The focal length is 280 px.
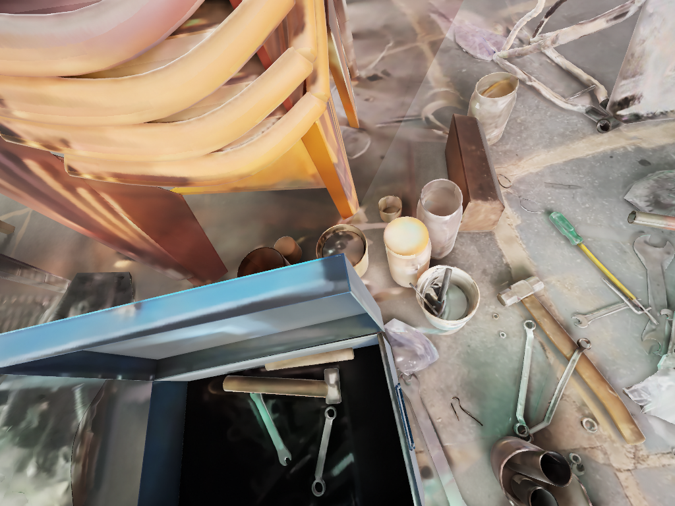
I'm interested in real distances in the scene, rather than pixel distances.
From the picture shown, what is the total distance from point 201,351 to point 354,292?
0.423 meters

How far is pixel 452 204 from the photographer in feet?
2.086

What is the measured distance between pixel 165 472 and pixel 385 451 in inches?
16.45

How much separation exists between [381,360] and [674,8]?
2.836 feet

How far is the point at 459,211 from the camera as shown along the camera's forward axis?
0.549 meters

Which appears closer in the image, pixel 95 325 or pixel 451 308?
pixel 95 325

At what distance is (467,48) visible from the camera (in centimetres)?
97.7

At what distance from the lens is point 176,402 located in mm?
602

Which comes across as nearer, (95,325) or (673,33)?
(95,325)

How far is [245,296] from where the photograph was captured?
11.61 inches

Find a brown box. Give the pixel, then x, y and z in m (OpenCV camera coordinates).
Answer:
(467, 159), at (0.299, -0.216, 0.652)

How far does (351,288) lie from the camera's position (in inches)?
10.82

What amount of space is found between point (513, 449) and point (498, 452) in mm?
46

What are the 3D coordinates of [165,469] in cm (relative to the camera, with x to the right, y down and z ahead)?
(-32.6, 41.2, 53.9)

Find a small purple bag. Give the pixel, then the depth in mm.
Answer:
[403,340], 627 mm

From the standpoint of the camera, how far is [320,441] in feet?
1.740

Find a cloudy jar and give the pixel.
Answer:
(433, 211)

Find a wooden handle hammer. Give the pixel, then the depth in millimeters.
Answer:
(533, 286), 603 millimeters

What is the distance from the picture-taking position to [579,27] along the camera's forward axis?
65.9cm

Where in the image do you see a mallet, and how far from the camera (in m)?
[329,392], 0.535 m

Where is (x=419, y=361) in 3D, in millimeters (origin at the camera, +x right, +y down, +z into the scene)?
(176, 232, 607)

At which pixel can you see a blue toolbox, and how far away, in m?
(118, 345), 0.454 m

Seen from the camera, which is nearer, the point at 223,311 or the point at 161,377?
the point at 223,311
